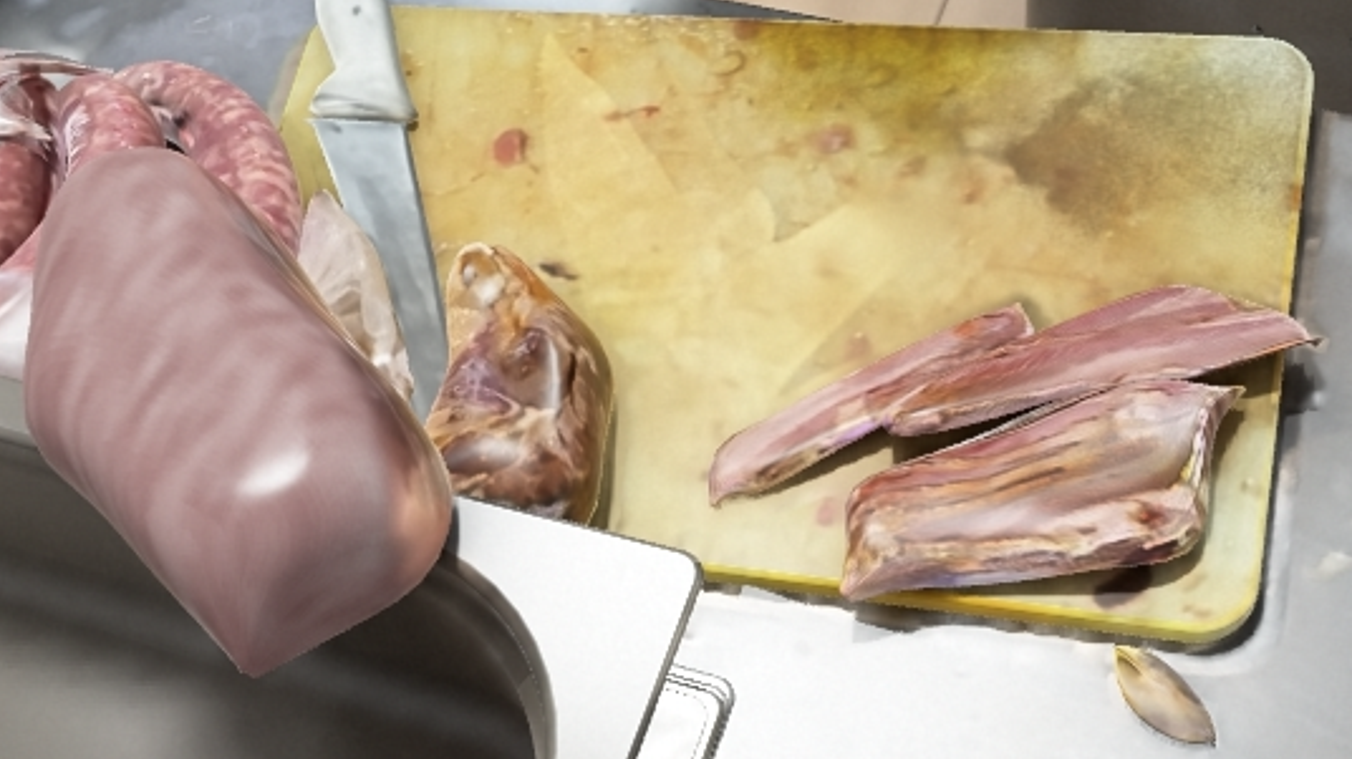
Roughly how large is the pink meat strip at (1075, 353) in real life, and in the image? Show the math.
Actual size ~ 14.9 cm
Edges: (921, 386), (1278, 310)
Size in the image = sqrt((1278 - 921)**2 + (386 - 310)**2) = 365 px
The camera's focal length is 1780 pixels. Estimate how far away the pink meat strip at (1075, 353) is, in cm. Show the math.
Depth = focal length * actual size / size in the image = 1780 * 14.9 / 365 = 72.7 cm
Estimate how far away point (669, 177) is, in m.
0.840
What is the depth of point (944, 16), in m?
1.837
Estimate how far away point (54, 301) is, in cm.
47.4
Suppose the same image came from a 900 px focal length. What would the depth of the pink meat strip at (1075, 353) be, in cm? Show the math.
Depth = focal length * actual size / size in the image = 900 * 14.9 / 365 = 36.7 cm
